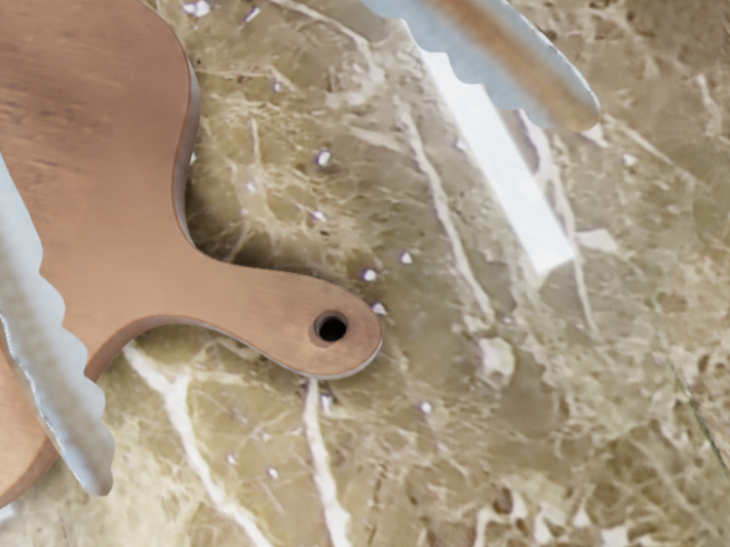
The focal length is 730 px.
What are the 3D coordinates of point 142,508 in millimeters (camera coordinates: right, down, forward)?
(-73, 77, 240)

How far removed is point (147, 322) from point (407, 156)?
4.30 inches

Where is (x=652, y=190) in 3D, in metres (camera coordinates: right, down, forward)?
(0.104, -0.030, 0.264)

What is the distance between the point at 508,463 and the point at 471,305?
55 millimetres

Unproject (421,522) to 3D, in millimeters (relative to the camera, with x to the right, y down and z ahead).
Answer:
(18, 82, 238)

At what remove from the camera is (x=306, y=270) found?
0.847 ft

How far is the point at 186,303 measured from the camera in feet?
0.781

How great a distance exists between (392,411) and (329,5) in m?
0.157

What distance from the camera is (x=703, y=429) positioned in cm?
24.4

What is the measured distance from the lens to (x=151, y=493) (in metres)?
0.241

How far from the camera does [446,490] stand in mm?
240

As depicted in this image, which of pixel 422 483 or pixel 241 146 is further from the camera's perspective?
pixel 241 146

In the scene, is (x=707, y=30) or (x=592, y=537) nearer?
(x=592, y=537)

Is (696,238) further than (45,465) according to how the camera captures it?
Yes

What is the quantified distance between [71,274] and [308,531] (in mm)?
115

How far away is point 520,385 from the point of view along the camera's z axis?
24.8cm

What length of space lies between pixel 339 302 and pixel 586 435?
0.094m

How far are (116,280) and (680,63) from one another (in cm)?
22.0

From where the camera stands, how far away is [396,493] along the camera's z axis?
0.240m

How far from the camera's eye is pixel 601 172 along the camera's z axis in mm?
266

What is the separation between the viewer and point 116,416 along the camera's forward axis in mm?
247
